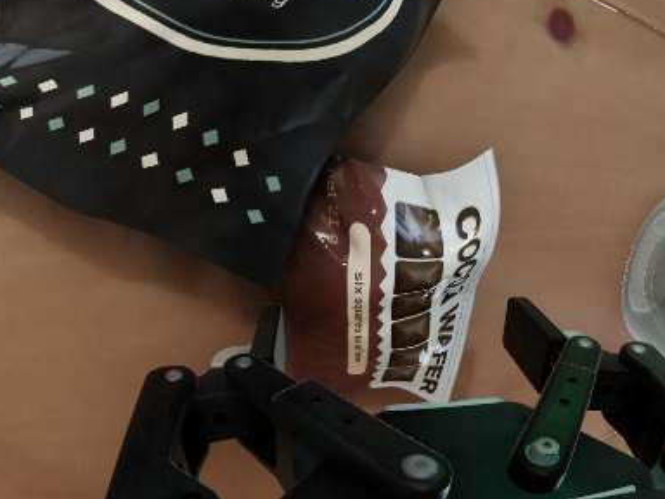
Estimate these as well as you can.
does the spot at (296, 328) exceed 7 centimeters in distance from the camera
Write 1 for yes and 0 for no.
1

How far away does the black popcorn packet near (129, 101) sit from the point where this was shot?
Approx. 9.9 centimeters

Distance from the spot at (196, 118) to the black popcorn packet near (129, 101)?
Approx. 1.9 centimeters

